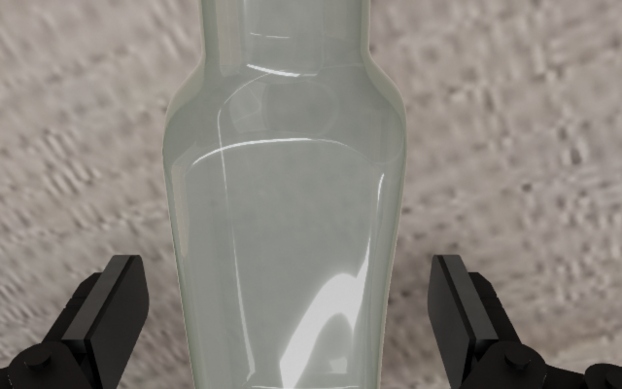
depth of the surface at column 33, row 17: 0.150 m
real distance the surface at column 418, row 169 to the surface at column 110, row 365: 0.110 m
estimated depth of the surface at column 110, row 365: 0.126 m
